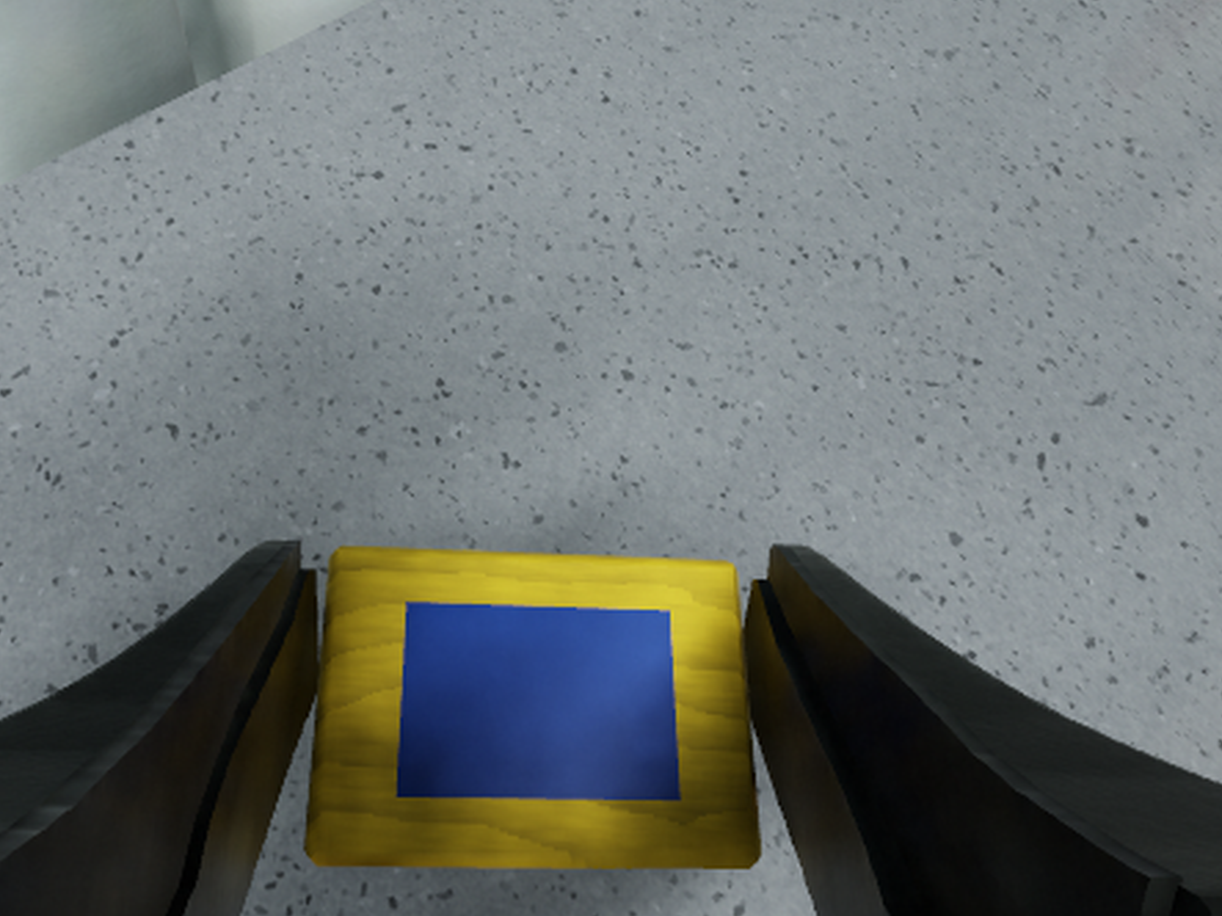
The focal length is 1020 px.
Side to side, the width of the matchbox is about 0.033 m.
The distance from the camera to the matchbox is 0.108 m.
